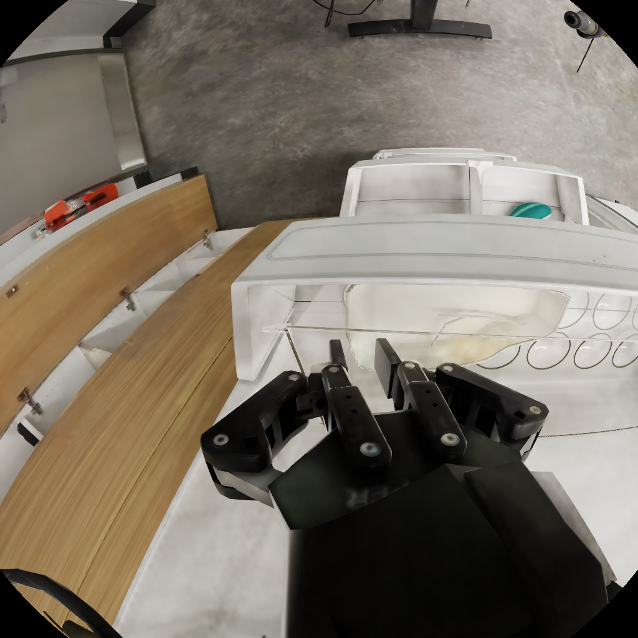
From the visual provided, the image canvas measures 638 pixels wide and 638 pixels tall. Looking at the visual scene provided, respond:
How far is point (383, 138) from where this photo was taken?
1.083 metres

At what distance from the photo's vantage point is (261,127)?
46.64 inches

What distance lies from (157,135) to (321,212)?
1211mm

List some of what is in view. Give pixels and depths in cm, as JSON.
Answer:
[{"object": "wooden cabinet door", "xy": [125, 243], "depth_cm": 98.1}]

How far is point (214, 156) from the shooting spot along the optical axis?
4.411 ft

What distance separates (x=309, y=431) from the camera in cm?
25.2

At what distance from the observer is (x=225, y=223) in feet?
5.299

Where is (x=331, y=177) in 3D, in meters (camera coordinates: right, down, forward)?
(0.061, -0.708, 1.275)

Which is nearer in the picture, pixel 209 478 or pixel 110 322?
pixel 209 478

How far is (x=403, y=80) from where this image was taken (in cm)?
87.5

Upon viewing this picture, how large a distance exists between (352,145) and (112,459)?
1448 mm

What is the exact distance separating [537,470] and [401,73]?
1.405 m

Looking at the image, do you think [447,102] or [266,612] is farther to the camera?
[447,102]

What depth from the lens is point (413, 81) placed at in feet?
2.839

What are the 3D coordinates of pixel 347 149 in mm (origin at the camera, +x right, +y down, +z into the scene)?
(135, -808, 1165)

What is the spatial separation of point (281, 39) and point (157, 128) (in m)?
0.956

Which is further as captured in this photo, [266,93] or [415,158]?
[266,93]

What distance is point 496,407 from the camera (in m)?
0.096
